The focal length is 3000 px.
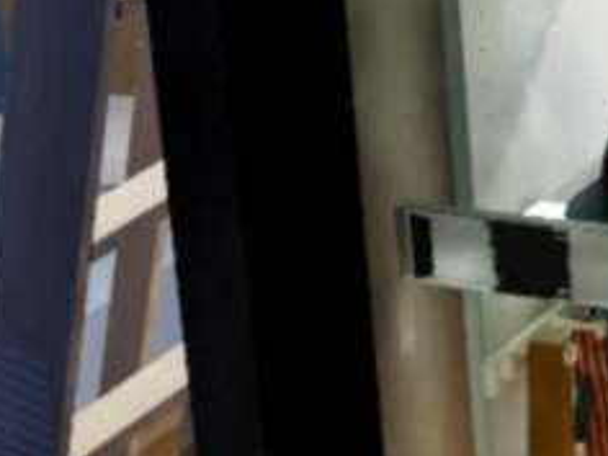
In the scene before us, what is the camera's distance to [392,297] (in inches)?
104.34

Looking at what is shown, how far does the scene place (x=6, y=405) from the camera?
2.99 metres

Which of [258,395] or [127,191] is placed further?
[127,191]

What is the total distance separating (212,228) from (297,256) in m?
0.08

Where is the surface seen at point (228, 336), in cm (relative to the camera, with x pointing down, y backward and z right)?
(9.6, -266.0, -6.7)

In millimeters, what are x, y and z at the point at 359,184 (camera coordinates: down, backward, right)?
(-38, -2579, 48)

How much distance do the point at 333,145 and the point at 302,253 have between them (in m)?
0.11

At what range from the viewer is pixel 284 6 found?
2.55m

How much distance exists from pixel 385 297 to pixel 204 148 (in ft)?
0.68

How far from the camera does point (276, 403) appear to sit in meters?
2.71

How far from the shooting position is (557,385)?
2.71 meters

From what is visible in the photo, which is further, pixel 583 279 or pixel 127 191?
pixel 127 191

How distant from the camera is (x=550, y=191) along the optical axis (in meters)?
2.80

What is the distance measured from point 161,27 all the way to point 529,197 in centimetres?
43.4

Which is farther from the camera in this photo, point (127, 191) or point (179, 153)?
point (127, 191)

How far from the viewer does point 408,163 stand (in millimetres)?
2648

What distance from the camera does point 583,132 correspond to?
2.85 meters
